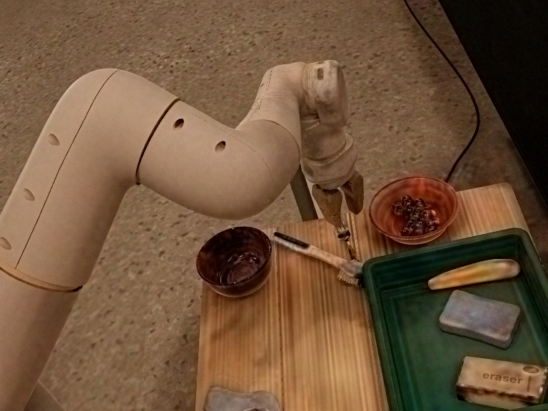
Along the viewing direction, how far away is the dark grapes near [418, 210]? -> roughly 1301 mm
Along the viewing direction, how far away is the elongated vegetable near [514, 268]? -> roughly 1171 mm
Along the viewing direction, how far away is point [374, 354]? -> roughly 1155 mm
